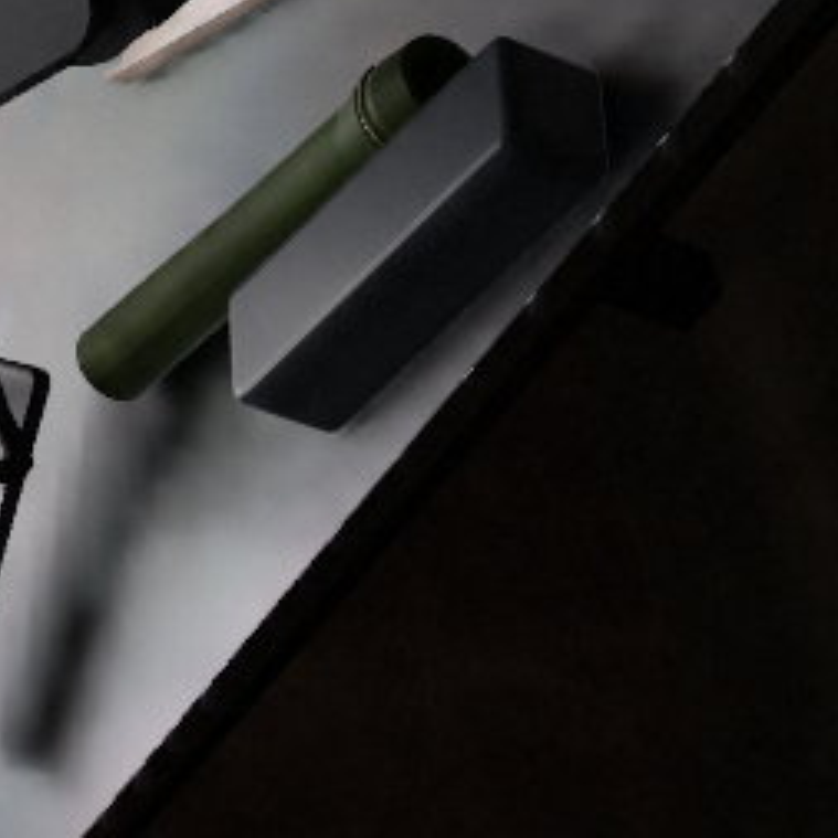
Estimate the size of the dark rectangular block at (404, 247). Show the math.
True size ≈ 21.7 cm
Endpoints: (244, 403), (589, 69)
Apparent size = sqrt((589 - 244)^2 + (403 - 69)^2) = 480 px
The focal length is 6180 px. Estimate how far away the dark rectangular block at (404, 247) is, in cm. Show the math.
Distance from the camera = focal length * true size / apparent size = 6180 * 21.7 / 480 = 279.4 cm
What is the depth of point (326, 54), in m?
2.82
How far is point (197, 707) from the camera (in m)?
2.75
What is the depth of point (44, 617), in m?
2.88
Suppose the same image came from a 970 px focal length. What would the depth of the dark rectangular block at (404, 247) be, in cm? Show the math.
Distance from the camera = focal length * true size / apparent size = 970 * 21.7 / 480 = 43.9 cm
